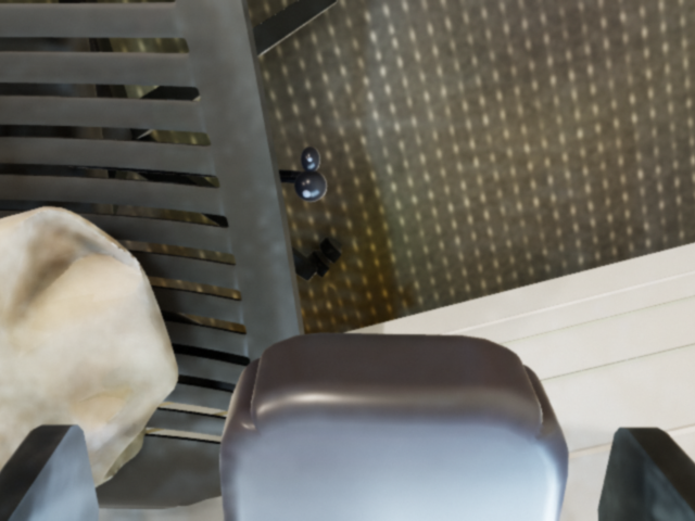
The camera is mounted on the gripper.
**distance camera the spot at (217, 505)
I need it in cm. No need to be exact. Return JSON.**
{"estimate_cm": 46}

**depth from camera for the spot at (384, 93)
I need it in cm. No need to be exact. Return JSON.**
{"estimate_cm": 73}

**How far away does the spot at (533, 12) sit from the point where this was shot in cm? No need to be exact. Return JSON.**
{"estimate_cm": 71}

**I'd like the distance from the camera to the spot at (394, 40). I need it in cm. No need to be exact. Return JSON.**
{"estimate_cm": 71}

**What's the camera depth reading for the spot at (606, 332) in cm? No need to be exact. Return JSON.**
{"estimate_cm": 55}

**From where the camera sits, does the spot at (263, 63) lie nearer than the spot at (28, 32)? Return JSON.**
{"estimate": false}

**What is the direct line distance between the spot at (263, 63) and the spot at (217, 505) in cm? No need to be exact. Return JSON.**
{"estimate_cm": 52}

